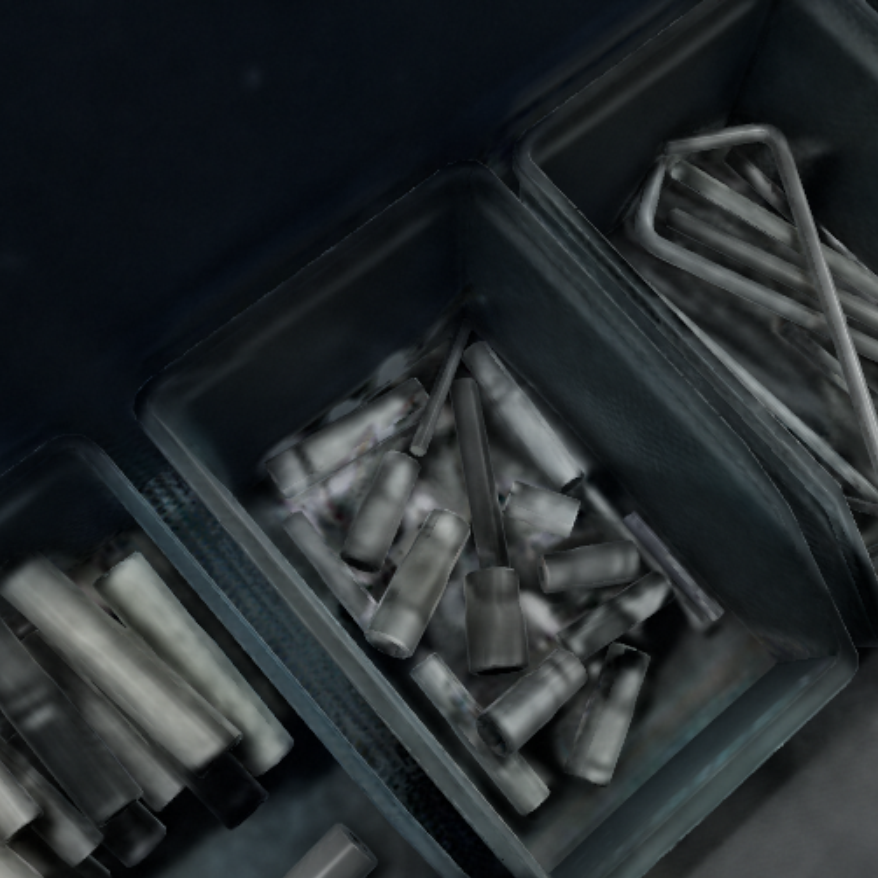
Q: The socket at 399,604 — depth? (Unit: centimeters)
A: 31.0 cm.
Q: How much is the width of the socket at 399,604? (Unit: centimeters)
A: 1.7 cm.
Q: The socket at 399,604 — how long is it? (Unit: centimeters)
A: 5.1 cm.
